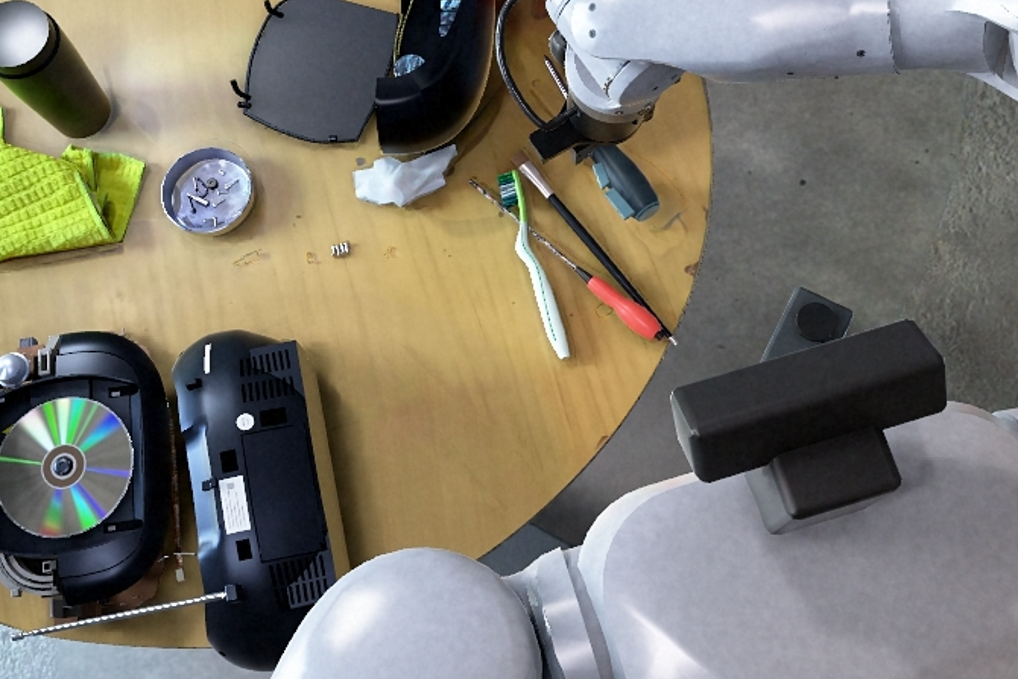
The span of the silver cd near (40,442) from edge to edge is 0.120 m.
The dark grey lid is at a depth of 1.254 m.
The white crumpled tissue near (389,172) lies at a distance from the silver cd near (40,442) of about 0.395 m.
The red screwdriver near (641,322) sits 1.135 m from the camera.
